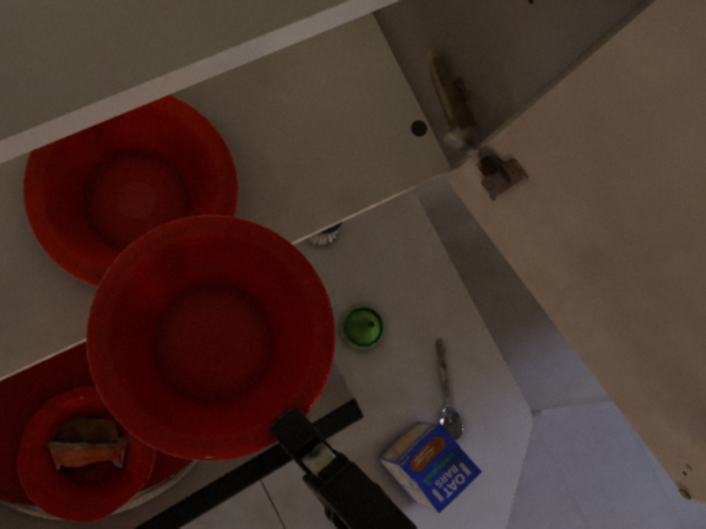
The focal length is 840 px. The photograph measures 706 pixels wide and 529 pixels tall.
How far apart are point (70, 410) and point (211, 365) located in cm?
47.3

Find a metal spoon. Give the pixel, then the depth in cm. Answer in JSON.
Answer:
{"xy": [454, 419], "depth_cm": 138.6}

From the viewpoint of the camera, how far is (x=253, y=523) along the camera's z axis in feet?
4.288

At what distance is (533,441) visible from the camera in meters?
2.159

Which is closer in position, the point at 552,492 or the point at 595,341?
the point at 595,341

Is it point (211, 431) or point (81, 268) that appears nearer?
point (211, 431)

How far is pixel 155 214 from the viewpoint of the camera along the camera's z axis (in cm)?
64.9

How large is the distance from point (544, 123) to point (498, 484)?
38.19 inches

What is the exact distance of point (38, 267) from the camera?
25.04 inches

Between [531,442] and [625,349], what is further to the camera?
[531,442]

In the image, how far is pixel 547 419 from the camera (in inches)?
85.62

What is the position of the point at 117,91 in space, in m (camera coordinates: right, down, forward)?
(-0.072, -0.053, 0.254)

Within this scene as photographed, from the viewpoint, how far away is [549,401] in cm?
169.3

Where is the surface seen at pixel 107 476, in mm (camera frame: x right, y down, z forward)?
(-286, 248, 975)

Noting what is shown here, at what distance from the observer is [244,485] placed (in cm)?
102.3

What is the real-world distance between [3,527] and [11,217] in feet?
1.602

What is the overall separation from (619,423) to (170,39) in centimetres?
214.5

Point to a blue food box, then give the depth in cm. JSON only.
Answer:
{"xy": [445, 468], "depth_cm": 124.3}

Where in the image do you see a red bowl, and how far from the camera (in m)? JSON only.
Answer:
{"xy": [123, 483], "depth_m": 0.950}

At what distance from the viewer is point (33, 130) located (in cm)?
25.0
